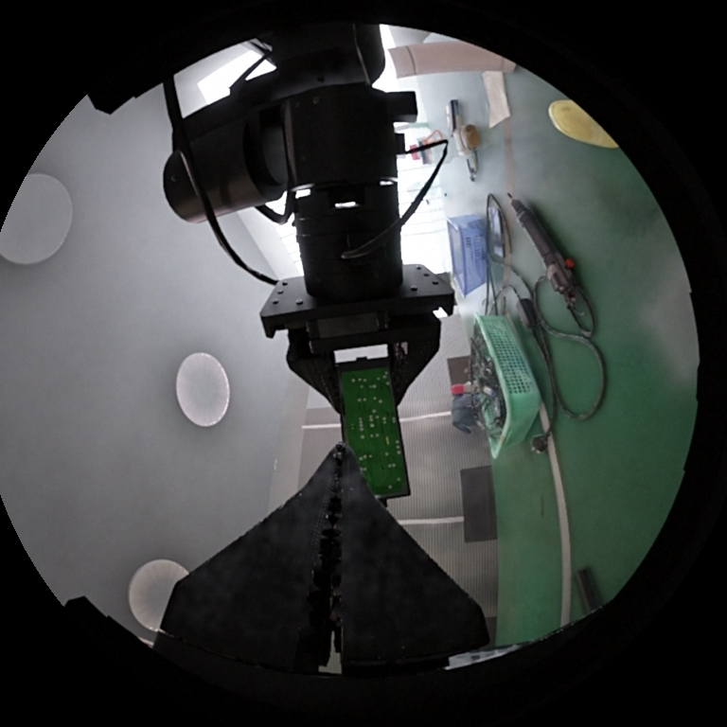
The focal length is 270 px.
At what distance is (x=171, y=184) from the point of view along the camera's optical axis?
95mm

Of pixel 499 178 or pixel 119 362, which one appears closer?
pixel 499 178

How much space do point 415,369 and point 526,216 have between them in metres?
0.45

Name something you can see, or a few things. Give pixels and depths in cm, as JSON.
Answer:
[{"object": "dark electric screwdriver", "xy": [567, 280], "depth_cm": 30.8}, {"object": "blue plastic basket", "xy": [469, 265], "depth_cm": 82.4}]

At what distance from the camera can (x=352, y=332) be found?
0.435 ft

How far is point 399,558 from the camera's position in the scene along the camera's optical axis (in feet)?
0.12

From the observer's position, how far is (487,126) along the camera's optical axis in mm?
406

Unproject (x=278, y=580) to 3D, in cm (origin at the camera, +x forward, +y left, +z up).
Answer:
(2.8, 1.2, -3.2)

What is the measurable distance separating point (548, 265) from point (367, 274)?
1.249 feet

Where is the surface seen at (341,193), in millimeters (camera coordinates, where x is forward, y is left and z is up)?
(106, 10, 79)

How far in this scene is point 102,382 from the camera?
105.5 cm

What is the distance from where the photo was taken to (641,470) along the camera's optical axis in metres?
0.18

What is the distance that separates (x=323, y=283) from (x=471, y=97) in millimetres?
758

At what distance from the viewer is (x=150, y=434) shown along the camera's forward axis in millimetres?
1360

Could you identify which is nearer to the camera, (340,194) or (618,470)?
(340,194)

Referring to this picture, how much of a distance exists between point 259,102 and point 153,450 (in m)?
2.01

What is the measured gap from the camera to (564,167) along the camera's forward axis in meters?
0.23
